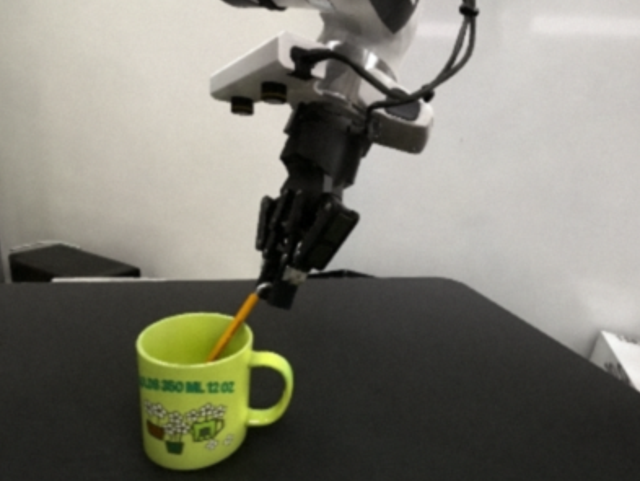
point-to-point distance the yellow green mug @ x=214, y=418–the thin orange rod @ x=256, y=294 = 10.4 cm
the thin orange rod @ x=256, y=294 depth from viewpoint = 34.2 cm
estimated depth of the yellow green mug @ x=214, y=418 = 29.3 cm
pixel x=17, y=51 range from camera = 168.9 cm
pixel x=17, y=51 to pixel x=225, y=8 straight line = 100.2 cm
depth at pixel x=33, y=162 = 178.5 cm
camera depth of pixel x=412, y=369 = 46.0 cm
